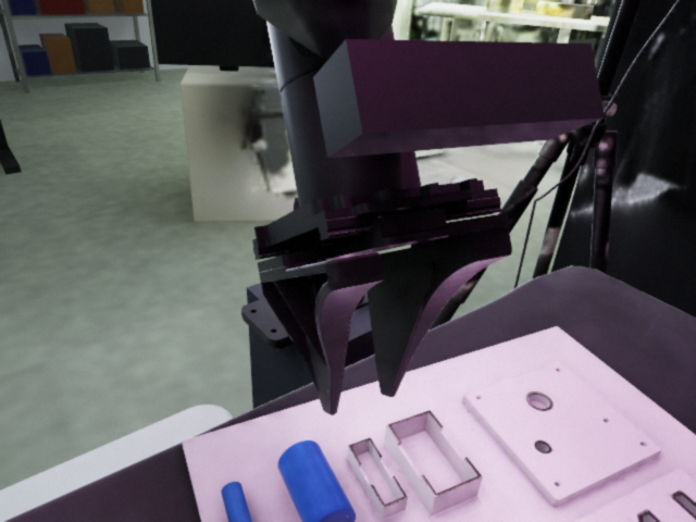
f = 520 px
estimated 3D distance, point (335, 184) to point (573, 442) (cm): 31
the thin blue rod located at (231, 499) range from camera (cm): 34
point (439, 48) camera depth (cm): 15
viewer distance to the large blue cylinder located at (297, 470) (cm): 34
